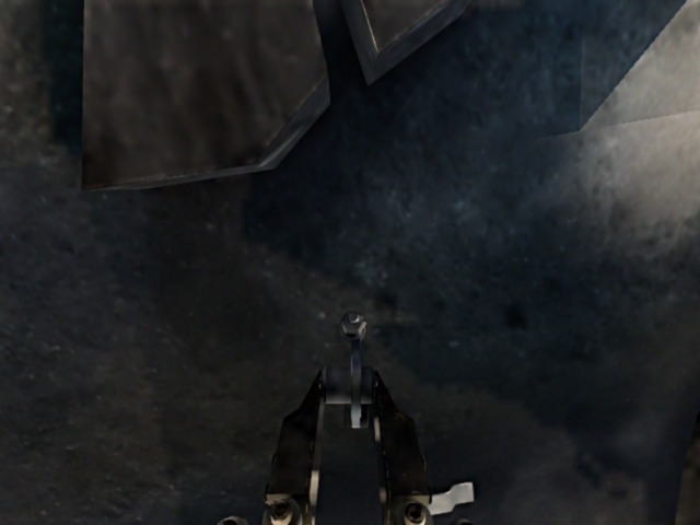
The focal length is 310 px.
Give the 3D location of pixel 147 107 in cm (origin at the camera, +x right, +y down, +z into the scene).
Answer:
(-7.5, -5.7, 11.6)

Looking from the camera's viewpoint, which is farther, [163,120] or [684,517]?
[684,517]

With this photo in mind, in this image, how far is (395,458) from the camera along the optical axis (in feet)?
0.325

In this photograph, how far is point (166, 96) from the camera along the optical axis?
4.55 inches

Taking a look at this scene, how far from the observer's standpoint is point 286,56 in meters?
0.114

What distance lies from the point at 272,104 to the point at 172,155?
0.143 feet

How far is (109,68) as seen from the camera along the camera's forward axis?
0.369ft

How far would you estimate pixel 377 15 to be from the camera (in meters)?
0.114

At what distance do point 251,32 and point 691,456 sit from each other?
0.905 feet

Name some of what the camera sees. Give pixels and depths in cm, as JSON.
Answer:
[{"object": "small thin grey plate", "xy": [463, 496], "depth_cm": 22.8}]

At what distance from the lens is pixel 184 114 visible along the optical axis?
0.385 feet

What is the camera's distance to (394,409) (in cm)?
11.8

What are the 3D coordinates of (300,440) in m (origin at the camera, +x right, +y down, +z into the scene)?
(-0.017, 0.059, 0.105)

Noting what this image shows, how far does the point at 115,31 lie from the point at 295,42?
63mm

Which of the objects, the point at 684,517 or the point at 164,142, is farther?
the point at 684,517

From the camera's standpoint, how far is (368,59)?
13.6 centimetres

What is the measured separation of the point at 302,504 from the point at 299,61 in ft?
0.478

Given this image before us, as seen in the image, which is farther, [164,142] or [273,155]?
[273,155]
